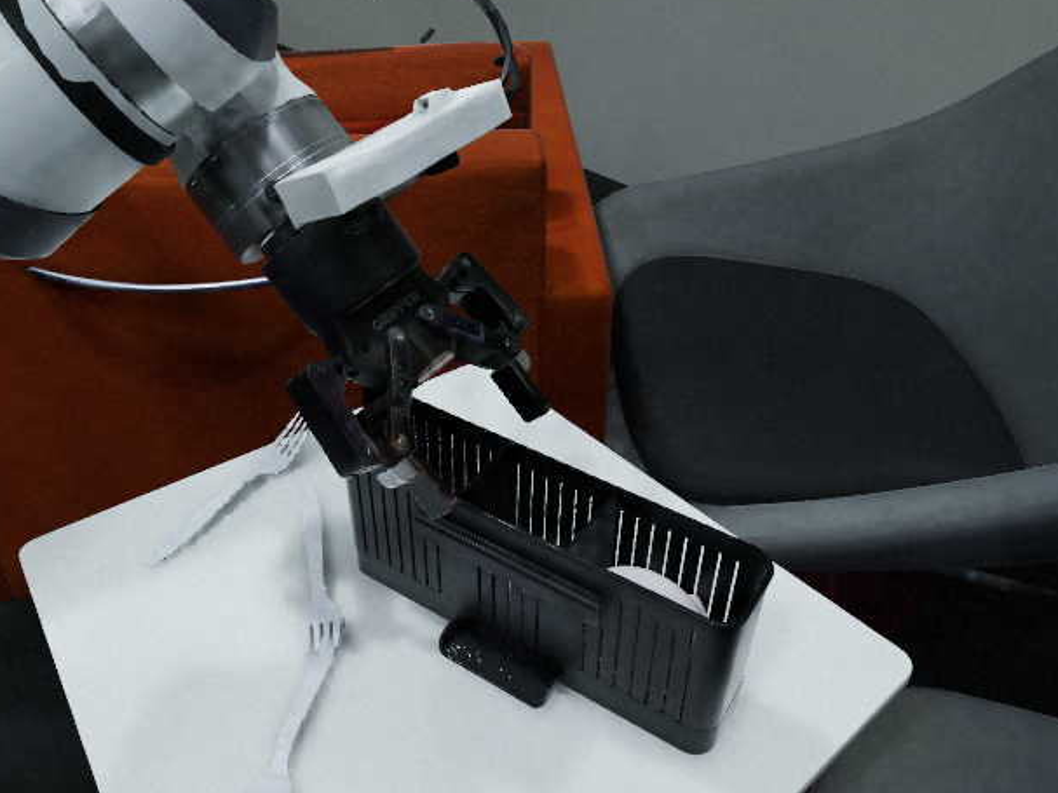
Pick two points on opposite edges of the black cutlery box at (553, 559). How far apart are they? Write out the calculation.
Physical size ≈ 10.8 cm
Endpoints: (515, 636), (596, 475)
Size in pixels = √((596 − 515)² + (636 − 475)²) = 180 px
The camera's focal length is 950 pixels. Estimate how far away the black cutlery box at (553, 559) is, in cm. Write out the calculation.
Depth = focal length × physical size ÷ size in pixels = 950 × 10.8 ÷ 180 = 57.0 cm
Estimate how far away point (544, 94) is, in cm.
142.6
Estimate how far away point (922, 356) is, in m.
1.257
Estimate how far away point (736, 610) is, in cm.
52.7
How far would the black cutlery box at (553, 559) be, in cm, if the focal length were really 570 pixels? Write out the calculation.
Depth = focal length × physical size ÷ size in pixels = 570 × 10.8 ÷ 180 = 34.2 cm
